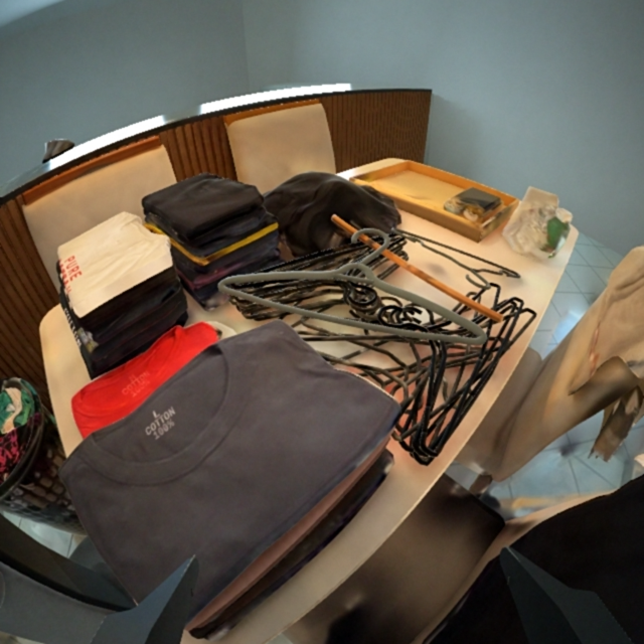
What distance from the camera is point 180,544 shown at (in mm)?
197

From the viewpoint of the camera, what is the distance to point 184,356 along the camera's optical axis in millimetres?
483

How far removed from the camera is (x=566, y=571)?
0.787 feet

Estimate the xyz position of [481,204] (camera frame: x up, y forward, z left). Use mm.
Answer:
(312, 786, -425)

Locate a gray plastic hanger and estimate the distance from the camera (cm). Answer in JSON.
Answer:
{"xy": [433, 336], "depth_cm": 43.7}

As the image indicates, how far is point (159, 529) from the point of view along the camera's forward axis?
20.4 cm

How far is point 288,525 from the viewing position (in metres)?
0.21

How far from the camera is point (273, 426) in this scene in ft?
0.90

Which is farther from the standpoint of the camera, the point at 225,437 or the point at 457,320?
the point at 457,320

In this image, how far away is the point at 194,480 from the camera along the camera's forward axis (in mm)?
236

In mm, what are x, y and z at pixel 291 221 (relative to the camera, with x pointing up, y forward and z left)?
(198, 641, 61)

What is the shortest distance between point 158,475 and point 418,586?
53.3cm

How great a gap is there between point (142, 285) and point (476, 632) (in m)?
0.69

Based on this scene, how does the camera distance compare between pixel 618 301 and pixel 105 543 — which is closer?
pixel 105 543

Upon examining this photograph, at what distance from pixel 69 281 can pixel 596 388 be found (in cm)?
84.7

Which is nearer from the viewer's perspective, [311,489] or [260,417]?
[311,489]

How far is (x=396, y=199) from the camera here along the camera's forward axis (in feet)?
2.82

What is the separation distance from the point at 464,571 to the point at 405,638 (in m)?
0.17
